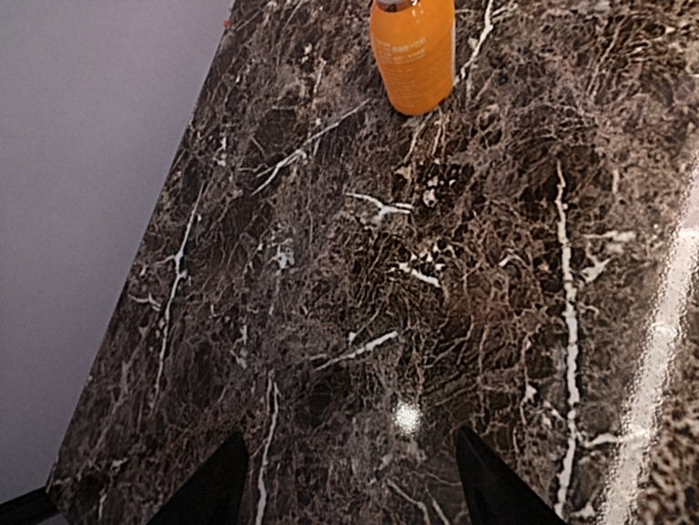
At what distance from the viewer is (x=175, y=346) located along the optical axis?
1.080 feet

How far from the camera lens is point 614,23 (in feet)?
0.715

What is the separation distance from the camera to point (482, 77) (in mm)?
250

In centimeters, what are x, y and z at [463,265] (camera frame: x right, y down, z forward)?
(9.4, 0.3, 22.6)

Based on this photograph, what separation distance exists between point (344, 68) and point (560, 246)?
0.286 metres

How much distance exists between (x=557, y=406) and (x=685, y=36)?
0.924ft

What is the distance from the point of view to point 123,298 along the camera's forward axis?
1.254ft

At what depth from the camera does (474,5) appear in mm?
267

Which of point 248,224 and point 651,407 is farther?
point 248,224

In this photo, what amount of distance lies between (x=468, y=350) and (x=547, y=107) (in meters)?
0.208

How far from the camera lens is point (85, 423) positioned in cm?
36.4

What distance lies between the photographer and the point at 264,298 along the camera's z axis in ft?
0.965

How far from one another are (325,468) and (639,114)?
1.219ft

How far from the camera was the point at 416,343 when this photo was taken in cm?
22.9

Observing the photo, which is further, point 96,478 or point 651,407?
point 96,478

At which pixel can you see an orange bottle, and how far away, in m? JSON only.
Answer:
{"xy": [418, 50], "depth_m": 0.199}

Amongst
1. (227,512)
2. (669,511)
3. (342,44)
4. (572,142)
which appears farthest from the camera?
(342,44)

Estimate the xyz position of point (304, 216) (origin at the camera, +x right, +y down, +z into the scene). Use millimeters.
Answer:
(-48, -49, 295)
